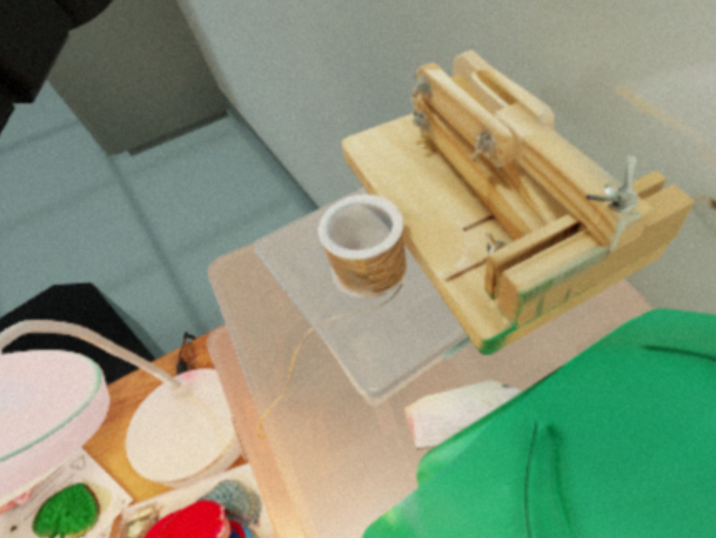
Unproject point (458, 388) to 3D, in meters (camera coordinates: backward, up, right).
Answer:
(-0.296, -0.076, 0.069)

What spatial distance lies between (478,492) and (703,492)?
0.352 ft

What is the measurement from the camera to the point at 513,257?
22.5 centimetres

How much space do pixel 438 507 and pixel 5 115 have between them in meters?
0.43

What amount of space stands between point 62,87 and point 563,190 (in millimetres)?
1880

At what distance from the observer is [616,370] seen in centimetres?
22.8

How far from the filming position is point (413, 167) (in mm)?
345

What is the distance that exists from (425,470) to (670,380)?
0.14m

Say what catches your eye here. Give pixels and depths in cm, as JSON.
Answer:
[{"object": "flat translucent box", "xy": [367, 345], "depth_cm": 28.8}, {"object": "white desk lamp", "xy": [40, 410], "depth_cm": 20.3}, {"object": "light wooden stand", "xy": [507, 269], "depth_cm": 23.0}]

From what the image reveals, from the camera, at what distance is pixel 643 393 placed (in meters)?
0.22

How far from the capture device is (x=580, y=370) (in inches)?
9.19

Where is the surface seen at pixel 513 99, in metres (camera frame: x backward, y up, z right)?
(-0.265, 0.101, 0.095)

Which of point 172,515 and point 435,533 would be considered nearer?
point 435,533

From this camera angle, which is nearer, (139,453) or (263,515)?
(263,515)

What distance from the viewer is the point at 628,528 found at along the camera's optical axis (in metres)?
0.19

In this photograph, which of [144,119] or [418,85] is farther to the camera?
[144,119]

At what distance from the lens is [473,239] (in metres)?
0.30

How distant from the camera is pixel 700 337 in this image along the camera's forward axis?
230 mm
